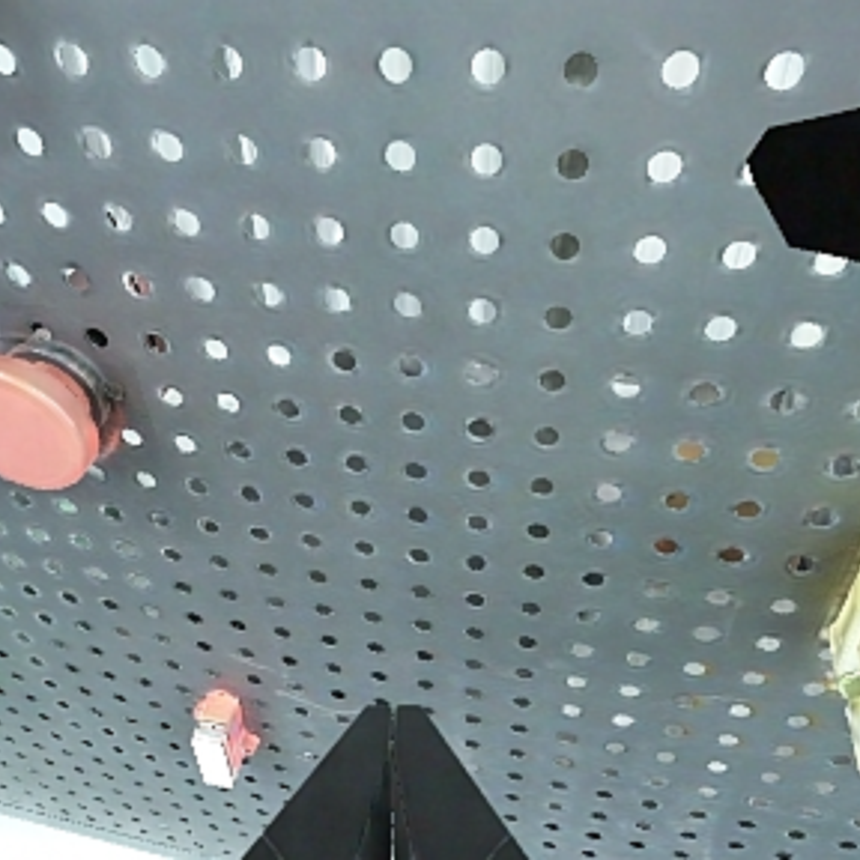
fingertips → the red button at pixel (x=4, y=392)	125 millimetres
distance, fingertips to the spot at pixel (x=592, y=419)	87 millimetres
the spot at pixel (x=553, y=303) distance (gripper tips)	89 millimetres
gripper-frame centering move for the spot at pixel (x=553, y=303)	right 32 millimetres; up 60 millimetres
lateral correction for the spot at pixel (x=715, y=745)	right
